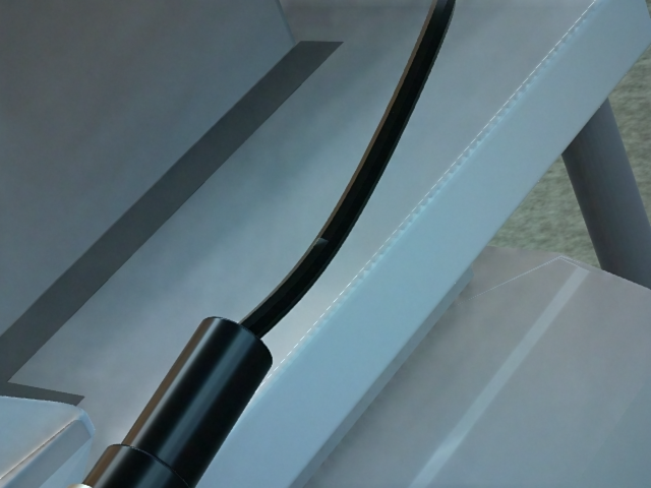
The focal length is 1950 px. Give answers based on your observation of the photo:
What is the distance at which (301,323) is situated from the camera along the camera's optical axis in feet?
2.000

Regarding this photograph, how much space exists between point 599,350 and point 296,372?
0.655ft

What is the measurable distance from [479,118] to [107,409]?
0.170 meters

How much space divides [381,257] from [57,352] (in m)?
0.113

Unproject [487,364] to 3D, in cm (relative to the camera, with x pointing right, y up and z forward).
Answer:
(6.3, -4.7, 75.6)

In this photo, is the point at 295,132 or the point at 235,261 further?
the point at 295,132

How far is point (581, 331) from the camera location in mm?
767

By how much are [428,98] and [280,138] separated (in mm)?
57

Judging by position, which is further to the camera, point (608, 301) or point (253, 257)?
point (608, 301)

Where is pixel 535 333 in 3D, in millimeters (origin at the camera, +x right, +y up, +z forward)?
(83, -35, 767)

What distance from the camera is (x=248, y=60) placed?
0.756 metres

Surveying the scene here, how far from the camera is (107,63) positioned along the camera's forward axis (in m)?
0.697

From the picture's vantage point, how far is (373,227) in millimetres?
642

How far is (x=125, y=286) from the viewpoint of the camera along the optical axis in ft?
2.184

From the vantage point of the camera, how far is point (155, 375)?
0.614 metres

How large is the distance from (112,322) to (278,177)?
8.5 centimetres

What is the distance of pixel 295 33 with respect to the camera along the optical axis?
785 mm

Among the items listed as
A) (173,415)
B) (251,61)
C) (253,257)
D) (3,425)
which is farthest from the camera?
(251,61)

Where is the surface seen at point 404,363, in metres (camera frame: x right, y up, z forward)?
(0.031, -0.047, 0.774)

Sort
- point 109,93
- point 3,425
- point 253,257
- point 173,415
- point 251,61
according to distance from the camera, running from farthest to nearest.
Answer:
1. point 251,61
2. point 109,93
3. point 253,257
4. point 3,425
5. point 173,415

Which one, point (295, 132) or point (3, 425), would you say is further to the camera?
point (295, 132)

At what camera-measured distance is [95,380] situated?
62.3cm

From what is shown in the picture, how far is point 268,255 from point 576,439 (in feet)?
0.504
